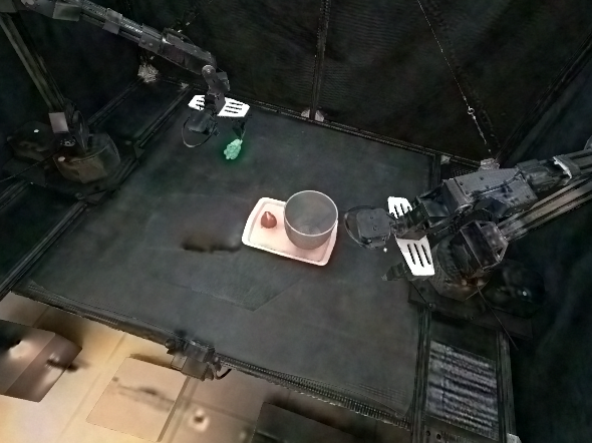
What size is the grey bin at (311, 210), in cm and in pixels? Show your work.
Real span ~ 13.9 cm
Edge pixels: (310, 190), (310, 249)
Apparent span = 249 - 190 = 59 px
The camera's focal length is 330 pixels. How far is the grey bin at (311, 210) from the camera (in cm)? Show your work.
Distance from the camera = focal length * real span / apparent span = 330 * 13.9 / 59 = 77.7 cm
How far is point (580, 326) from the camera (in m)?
0.582
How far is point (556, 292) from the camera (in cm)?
74.9
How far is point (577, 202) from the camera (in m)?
0.593
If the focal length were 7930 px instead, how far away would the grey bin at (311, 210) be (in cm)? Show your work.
Distance from the camera = focal length * real span / apparent span = 7930 * 13.9 / 59 = 1868.3 cm
